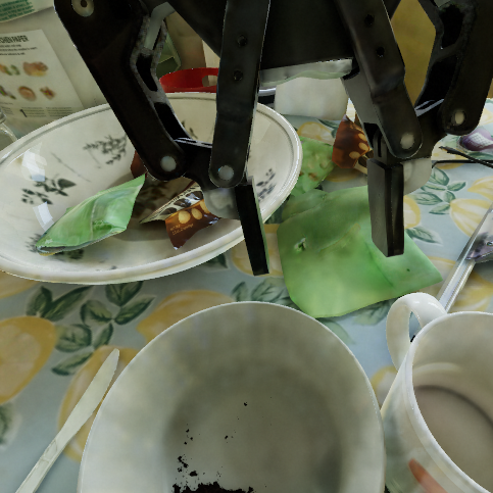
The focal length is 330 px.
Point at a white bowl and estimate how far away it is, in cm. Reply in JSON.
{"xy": [222, 394], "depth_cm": 23.0}
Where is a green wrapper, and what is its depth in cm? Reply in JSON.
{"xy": [117, 202], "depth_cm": 33.2}
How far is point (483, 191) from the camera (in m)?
0.397
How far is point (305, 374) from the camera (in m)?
0.225
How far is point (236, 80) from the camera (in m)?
0.097
